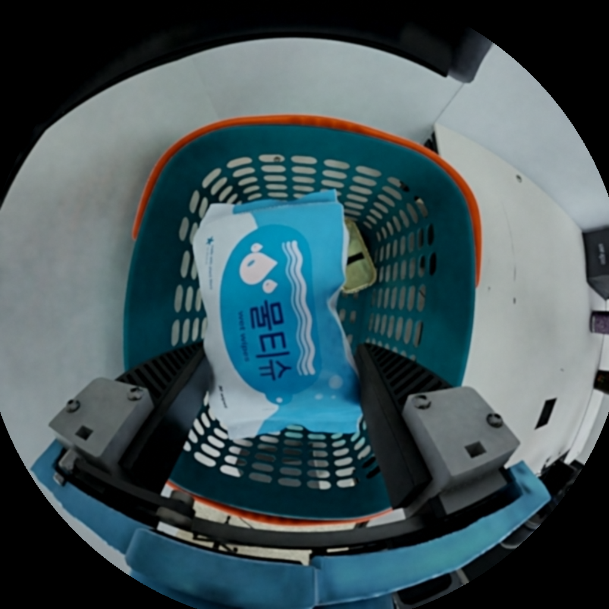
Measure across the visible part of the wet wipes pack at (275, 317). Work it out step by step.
Real size ≈ 6.2 cm
Edge pixels: (207, 324), (336, 311)
Apparent size = √((336 - 207)² + (324 - 311)²) = 130 px
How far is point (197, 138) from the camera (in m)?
0.141
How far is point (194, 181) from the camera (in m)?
0.173
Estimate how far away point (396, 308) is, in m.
0.236
